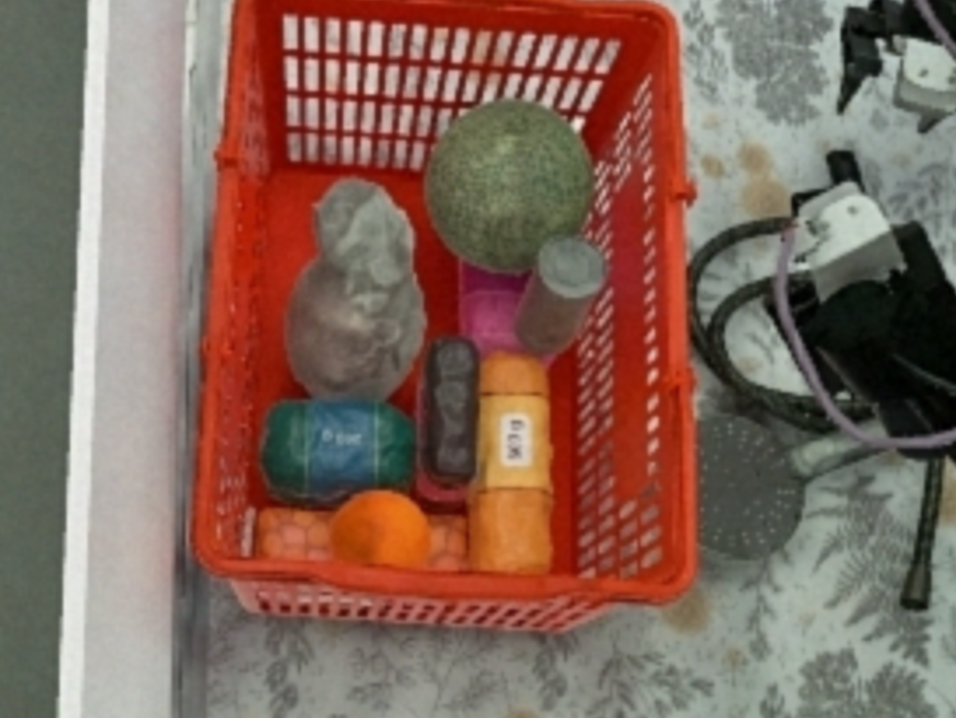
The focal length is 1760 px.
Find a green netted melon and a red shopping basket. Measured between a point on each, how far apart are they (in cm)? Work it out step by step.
Green netted melon: at (513, 190), depth: about 127.4 cm
Red shopping basket: at (439, 1), depth: about 127.6 cm
Gap across the image: about 14.7 cm
Depth gap = 127.6 - 127.4 = 0.2 cm
Distance = sqrt(gap across the image^2 + depth gap^2) = sqrt(14.7^2 + 0.2^2) = 14.7 cm
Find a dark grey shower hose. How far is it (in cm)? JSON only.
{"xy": [716, 341], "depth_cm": 141.9}
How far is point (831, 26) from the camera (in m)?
1.571
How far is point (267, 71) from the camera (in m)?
1.354
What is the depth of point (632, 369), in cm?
126.2
